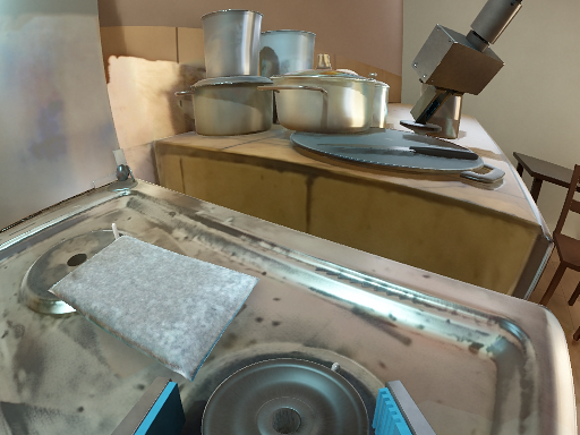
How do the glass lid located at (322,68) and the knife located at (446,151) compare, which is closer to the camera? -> knife
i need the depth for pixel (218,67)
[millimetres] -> 503
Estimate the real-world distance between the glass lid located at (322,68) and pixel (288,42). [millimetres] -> 211
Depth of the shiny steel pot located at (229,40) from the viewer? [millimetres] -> 473
